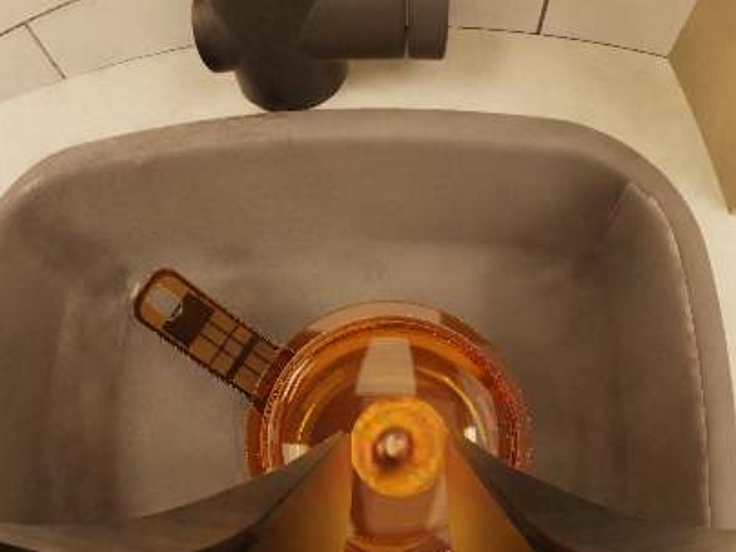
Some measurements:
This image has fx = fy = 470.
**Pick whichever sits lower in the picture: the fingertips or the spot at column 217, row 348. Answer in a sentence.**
The fingertips are lower in the picture.

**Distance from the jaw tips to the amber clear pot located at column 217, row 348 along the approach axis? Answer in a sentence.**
The forward distance from the fingertips along the tool axis to the amber clear pot located at column 217, row 348 is 3.8 centimeters.

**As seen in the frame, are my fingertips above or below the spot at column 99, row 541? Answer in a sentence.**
The fingertips appear above the spot at column 99, row 541 in the frame.

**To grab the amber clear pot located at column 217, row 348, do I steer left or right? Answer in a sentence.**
To bring the tool in line with the amber clear pot located at column 217, row 348, nudge it left.

